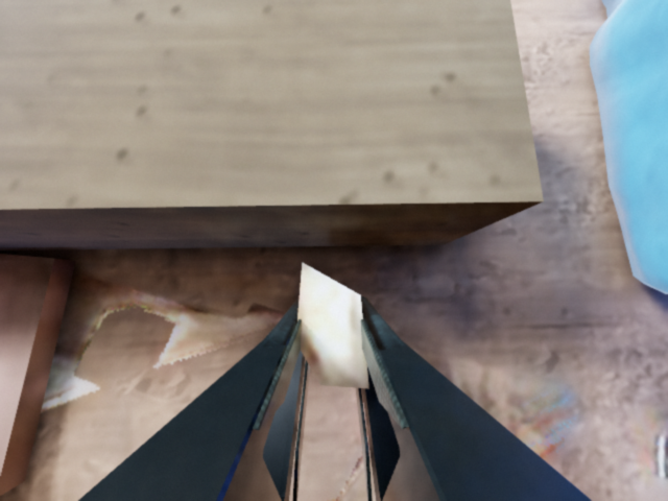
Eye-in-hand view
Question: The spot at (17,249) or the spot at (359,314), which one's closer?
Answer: Of the spot at (359,314) and the spot at (17,249), the camera is closer to the spot at (359,314).

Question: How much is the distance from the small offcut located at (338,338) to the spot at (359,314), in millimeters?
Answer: The distance of the small offcut located at (338,338) from the spot at (359,314) is about 11 millimetres.

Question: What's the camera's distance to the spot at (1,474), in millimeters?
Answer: From the lens, the spot at (1,474) is about 98 millimetres away.

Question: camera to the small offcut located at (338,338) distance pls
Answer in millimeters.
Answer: The distance from the camera to the small offcut located at (338,338) is 74 millimetres.

